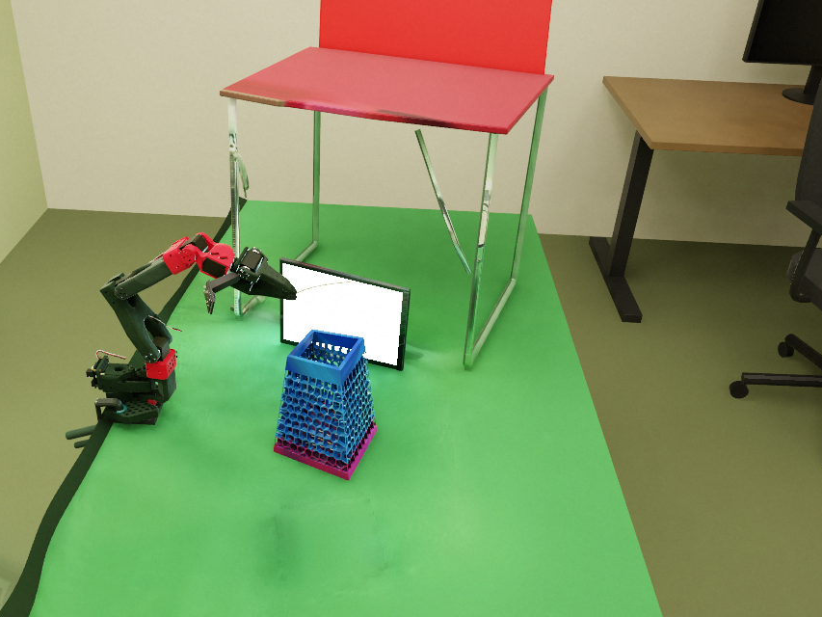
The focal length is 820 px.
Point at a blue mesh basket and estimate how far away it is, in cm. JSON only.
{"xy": [352, 386], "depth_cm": 126.9}
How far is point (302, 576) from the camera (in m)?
1.104
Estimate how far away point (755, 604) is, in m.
1.997
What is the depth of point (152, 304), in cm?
308.5
